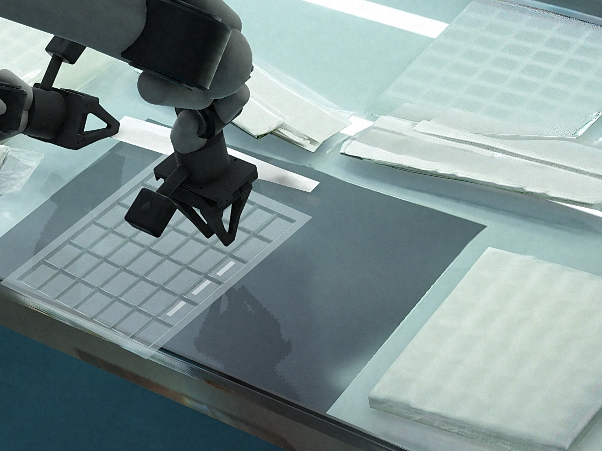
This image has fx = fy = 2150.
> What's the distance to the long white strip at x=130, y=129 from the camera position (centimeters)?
approx. 263 cm
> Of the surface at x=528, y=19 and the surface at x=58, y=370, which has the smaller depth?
the surface at x=528, y=19
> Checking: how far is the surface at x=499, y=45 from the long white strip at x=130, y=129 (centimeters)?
approx. 47 cm
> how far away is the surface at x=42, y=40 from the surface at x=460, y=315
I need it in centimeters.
approx. 76 cm
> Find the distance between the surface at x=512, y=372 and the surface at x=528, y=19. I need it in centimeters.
approx. 65 cm
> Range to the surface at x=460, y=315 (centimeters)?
approx. 227 cm
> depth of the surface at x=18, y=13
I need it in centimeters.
approx. 193 cm
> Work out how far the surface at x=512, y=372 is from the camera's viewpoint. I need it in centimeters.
approx. 219 cm
